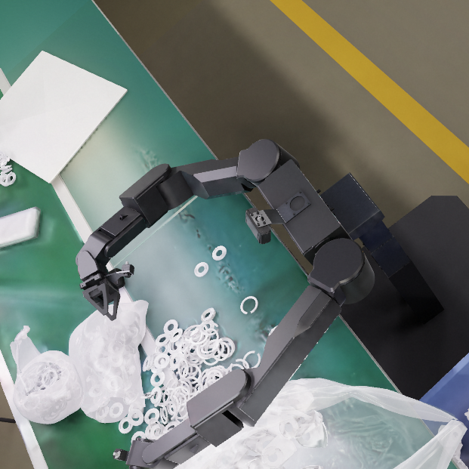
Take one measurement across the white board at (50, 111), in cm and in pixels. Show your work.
Real span ≈ 42.1 cm
Edge pixels: (10, 159), (85, 70)
Apparent span = √((85 - 10)² + (159 - 70)²) = 116 px
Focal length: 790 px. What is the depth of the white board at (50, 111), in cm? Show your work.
Distance from the camera = focal length · real span / apparent span = 790 · 42.1 / 116 = 286.7 cm
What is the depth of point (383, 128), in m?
3.157
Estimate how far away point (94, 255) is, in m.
2.099
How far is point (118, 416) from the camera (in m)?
2.145
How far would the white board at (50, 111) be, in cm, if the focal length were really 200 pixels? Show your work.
Distance from the camera = focal length · real span / apparent span = 200 · 42.1 / 116 = 72.6 cm
